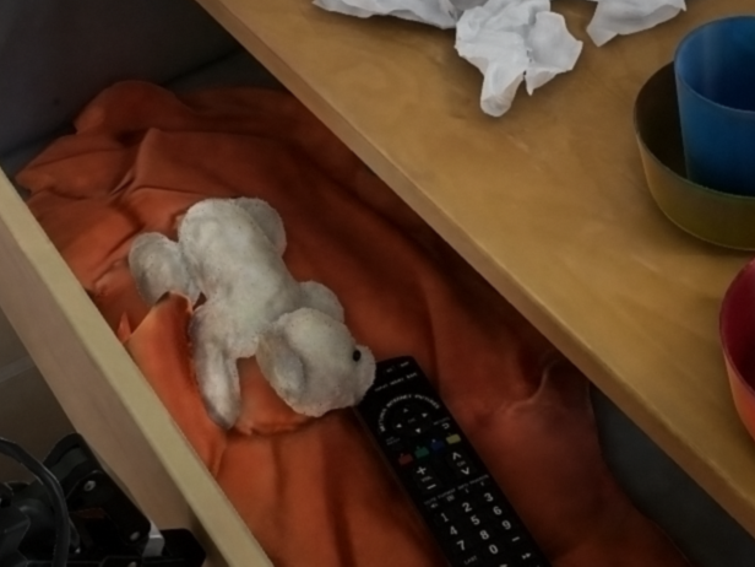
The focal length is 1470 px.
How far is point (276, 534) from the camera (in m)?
0.87
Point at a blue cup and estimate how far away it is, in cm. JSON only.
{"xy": [748, 140], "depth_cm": 69.5}
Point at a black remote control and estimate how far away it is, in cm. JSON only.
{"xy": [461, 506], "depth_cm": 85.0}
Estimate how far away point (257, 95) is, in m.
1.21
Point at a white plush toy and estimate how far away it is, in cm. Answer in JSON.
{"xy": [305, 329], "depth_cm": 87.7}
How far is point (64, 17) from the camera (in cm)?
115.2
